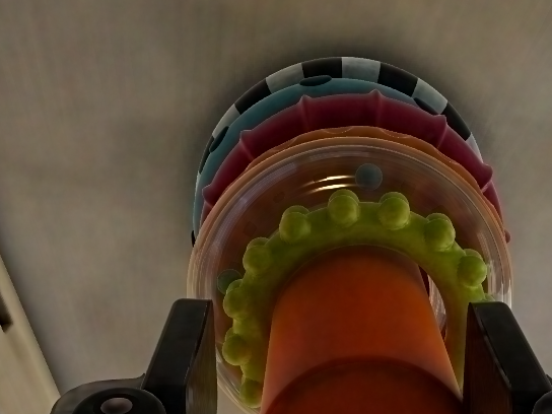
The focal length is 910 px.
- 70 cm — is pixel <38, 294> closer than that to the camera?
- Yep
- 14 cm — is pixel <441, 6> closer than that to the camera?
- Nope
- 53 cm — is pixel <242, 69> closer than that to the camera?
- Yep
